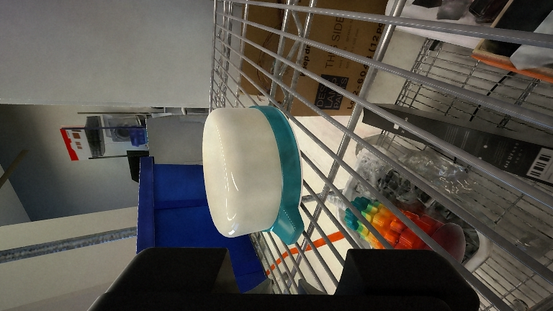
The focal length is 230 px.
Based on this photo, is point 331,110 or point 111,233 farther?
point 331,110

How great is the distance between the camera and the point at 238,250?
0.292 meters

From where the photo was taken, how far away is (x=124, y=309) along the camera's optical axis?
0.035m

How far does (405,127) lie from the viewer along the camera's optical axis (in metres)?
0.105

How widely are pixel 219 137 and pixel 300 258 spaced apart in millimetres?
132

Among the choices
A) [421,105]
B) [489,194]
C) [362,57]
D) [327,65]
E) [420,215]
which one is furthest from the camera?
[327,65]

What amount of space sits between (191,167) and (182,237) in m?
0.155

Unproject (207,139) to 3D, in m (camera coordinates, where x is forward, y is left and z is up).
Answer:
(0.217, 0.066, 0.016)

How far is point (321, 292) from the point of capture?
0.333 feet

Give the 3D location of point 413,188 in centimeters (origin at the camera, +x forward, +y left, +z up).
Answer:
(57.7, -35.1, -8.4)

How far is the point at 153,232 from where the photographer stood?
27.0 cm

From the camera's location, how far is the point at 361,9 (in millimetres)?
831

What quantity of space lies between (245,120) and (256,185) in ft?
0.176

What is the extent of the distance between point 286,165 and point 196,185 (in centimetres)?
24.5

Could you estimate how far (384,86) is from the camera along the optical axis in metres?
0.913

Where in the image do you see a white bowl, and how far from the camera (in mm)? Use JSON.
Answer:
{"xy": [241, 168], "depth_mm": 163}

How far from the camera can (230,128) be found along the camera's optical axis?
17.2cm

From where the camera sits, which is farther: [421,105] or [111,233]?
[421,105]
